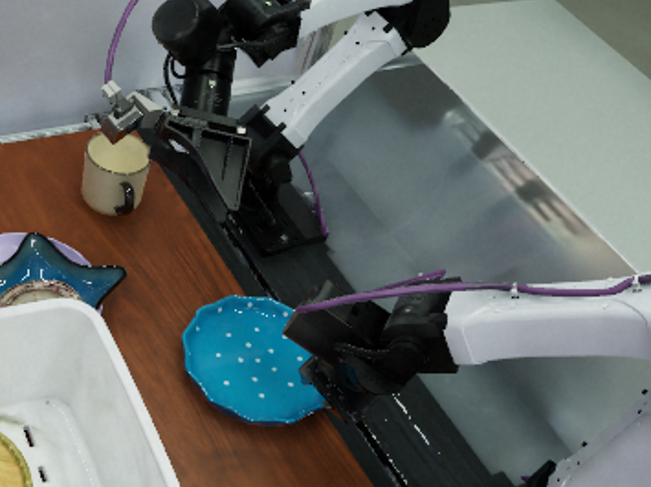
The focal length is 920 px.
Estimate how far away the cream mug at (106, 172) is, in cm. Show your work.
True size ≈ 8.4 cm
Edges: (84, 169), (146, 178)
Size in pixels = √((146 - 84)² + (178 - 169)²) = 63 px
Depth = focal length × true size / size in pixels = 920 × 8.4 / 63 = 122.7 cm
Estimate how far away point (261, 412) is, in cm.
109.6
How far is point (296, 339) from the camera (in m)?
0.895
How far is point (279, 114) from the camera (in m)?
1.218
